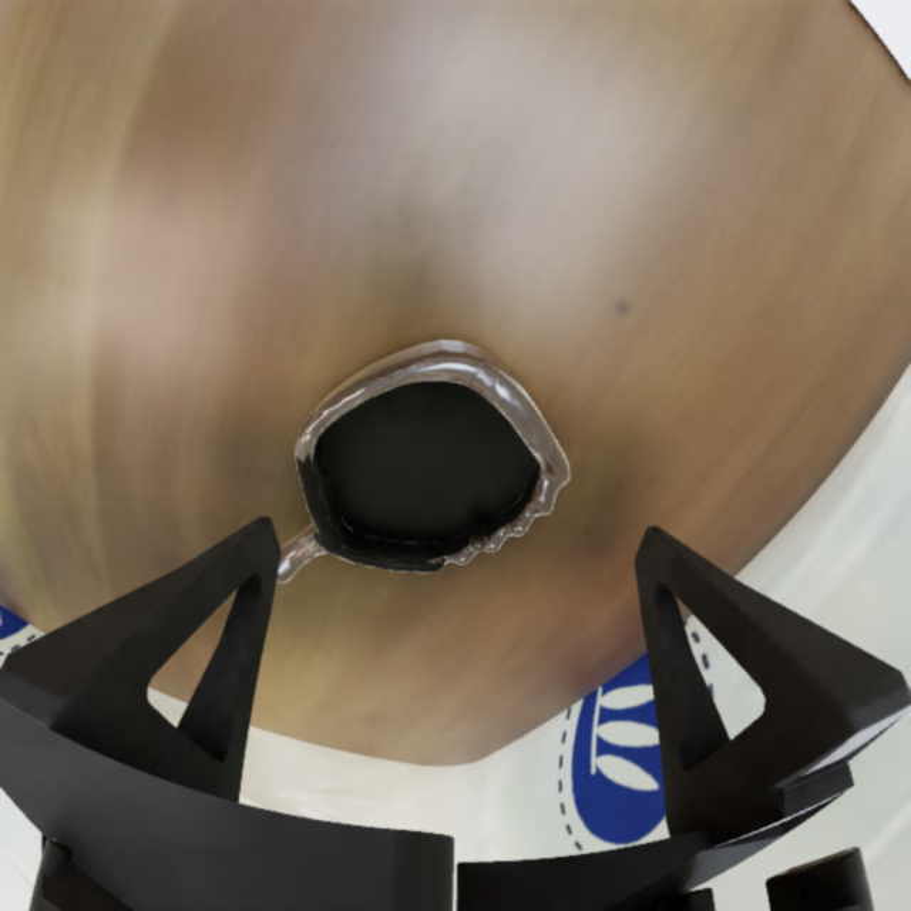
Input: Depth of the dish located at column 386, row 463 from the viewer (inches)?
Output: 5.0 inches
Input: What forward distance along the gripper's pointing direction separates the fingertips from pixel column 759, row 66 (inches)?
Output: 1.5 inches
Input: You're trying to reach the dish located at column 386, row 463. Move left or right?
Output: left
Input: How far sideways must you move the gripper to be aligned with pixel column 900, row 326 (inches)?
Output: right 6.8 inches
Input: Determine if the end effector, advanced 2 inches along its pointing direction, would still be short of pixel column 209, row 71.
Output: no
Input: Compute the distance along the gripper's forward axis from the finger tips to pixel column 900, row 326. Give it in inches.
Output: 1.6 inches
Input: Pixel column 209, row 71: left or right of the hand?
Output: left
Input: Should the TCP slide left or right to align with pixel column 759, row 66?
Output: right
